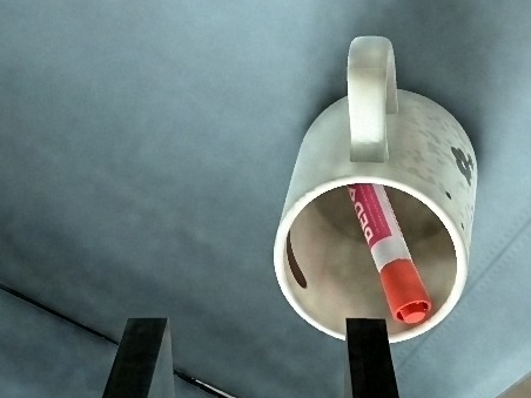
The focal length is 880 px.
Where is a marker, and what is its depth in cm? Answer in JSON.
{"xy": [378, 220], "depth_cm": 42.0}
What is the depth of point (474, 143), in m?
0.467
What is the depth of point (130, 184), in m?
0.505
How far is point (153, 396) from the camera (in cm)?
14.5
